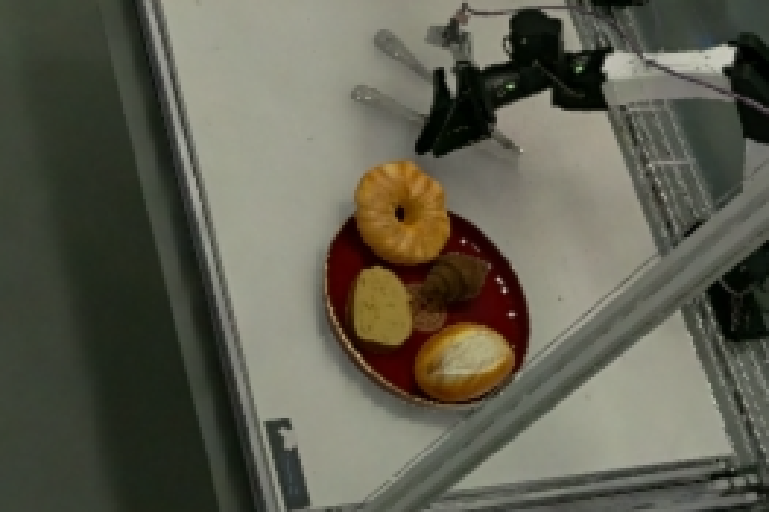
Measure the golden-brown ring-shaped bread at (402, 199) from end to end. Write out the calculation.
Actual size ≈ 13.3 cm
Opposite edges: (402, 161), (402, 262)
Size in the image = 262 - 161 = 101 px
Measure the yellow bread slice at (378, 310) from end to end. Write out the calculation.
Actual size ≈ 11.7 cm
Opposite edges: (378, 266), (378, 354)
Size in the image = 354 - 266 = 88 px
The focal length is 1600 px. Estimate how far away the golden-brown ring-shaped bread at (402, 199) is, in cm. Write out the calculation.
Distance from the camera = focal length · actual size / size in the image = 1600 · 13.3 / 101 = 210.7 cm
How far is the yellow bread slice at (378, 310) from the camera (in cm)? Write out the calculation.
Distance from the camera = focal length · actual size / size in the image = 1600 · 11.7 / 88 = 212.7 cm
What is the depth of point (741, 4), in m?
2.816
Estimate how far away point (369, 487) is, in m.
1.922
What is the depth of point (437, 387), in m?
2.004
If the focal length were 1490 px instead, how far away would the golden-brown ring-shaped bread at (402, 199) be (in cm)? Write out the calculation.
Distance from the camera = focal length · actual size / size in the image = 1490 · 13.3 / 101 = 196.2 cm
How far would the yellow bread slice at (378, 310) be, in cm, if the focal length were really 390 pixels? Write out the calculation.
Distance from the camera = focal length · actual size / size in the image = 390 · 11.7 / 88 = 51.9 cm
